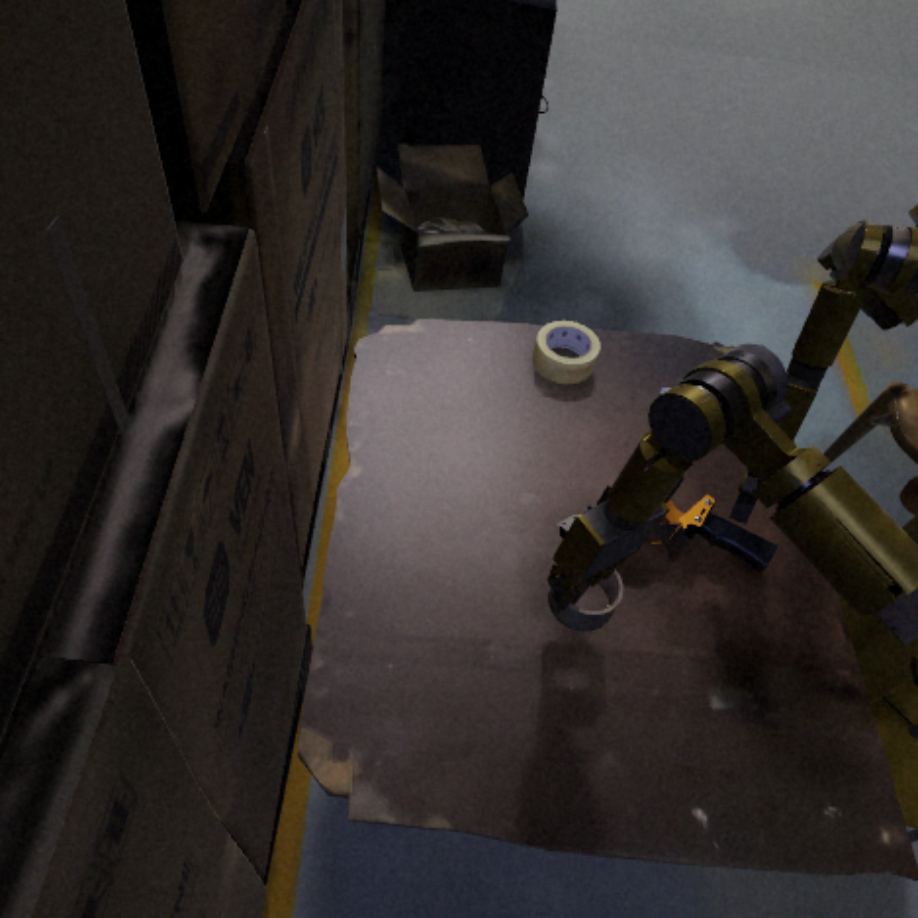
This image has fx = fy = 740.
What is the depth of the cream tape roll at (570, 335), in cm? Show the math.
True size ~ 10.5 cm
Opposite edges: (535, 342), (594, 362)
Size in the image = sqrt((594 - 535)**2 + (362 - 342)**2) = 62 px
Depth = focal length * true size / size in the image = 740 * 10.5 / 62 = 125.3 cm
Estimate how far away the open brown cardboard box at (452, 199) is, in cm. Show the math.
True size ~ 52.0 cm
Opposite edges: (449, 145), (457, 289)
Size in the image = sqrt((457 - 449)**2 + (289 - 145)**2) = 144 px
Depth = focal length * true size / size in the image = 740 * 52.0 / 144 = 267.2 cm
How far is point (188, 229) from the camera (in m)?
0.805
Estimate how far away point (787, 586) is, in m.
1.083
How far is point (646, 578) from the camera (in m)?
1.081
